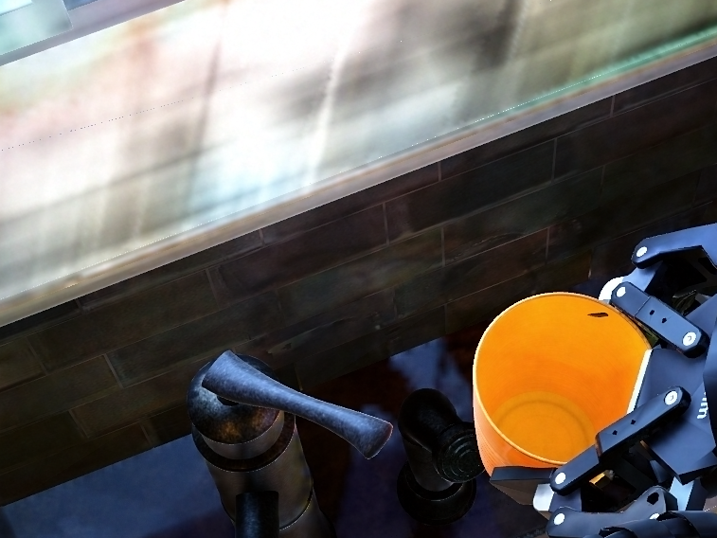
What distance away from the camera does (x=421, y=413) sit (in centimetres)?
82.4

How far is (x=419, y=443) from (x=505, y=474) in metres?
0.212

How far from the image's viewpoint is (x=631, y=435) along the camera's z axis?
0.587m

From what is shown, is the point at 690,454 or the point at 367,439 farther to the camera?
the point at 367,439

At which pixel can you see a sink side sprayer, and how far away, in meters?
(444, 459), 0.803 meters

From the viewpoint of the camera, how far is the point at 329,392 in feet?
3.170

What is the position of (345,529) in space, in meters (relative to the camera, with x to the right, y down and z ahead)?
(-0.008, 0.155, 0.925)

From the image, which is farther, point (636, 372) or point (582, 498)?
point (636, 372)

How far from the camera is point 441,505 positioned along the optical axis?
2.984 ft

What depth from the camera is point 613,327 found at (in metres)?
0.654

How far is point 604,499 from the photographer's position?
0.615 m

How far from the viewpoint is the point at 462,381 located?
3.161 ft

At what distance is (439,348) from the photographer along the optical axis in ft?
3.199

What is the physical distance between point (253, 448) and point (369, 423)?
0.104m

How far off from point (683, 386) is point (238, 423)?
0.215m

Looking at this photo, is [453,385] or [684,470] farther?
[453,385]

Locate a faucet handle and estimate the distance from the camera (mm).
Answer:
[353, 426], 639 mm

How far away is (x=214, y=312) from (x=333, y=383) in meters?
0.150

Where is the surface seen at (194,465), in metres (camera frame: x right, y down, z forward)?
(-0.100, 0.120, 0.950)
